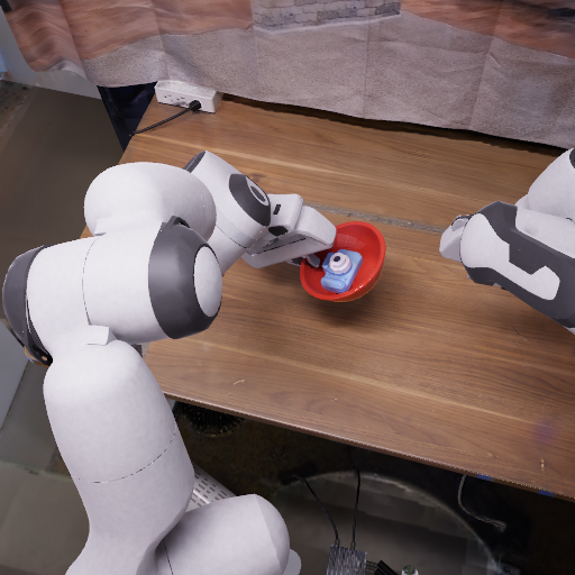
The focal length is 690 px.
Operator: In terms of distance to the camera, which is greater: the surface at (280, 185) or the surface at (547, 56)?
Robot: surface at (280, 185)
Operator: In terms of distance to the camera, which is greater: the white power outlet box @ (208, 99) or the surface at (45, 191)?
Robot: surface at (45, 191)
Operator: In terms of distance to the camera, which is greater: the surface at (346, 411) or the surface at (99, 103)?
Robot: surface at (99, 103)
